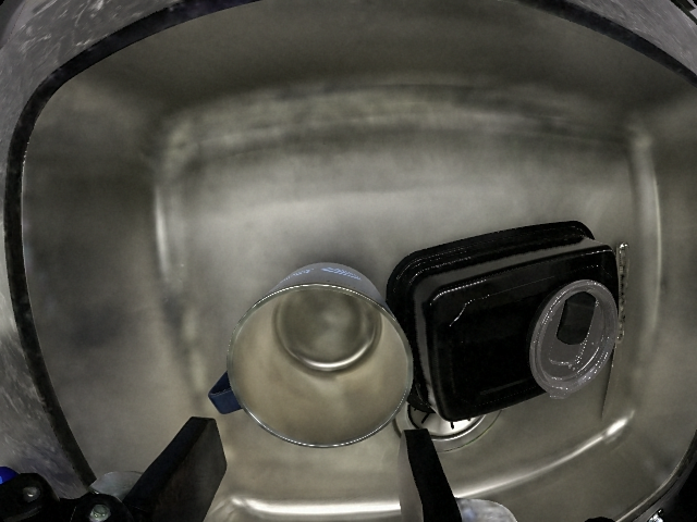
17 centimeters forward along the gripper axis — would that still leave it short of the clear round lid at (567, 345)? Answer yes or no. no
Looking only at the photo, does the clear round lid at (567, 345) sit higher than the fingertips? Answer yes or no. yes
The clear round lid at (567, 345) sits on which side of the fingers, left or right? right
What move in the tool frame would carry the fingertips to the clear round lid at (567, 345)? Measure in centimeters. right: 17.8 centimeters, down: 2.0 centimeters and forward: 10.2 centimeters
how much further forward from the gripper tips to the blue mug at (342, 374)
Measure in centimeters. approx. 13.3 centimeters
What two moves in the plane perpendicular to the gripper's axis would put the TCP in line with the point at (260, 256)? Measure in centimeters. left: 5.7 centimeters and up: 4.4 centimeters
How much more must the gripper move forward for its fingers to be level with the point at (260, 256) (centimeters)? approx. 15.8 centimeters
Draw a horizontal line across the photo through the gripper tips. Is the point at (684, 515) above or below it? below
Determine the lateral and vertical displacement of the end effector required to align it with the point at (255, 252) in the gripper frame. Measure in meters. left: 0.062 meters and up: 0.046 meters
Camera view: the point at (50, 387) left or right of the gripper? left
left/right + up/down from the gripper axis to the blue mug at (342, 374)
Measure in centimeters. right: 0.7 centimeters and down: 4.3 centimeters
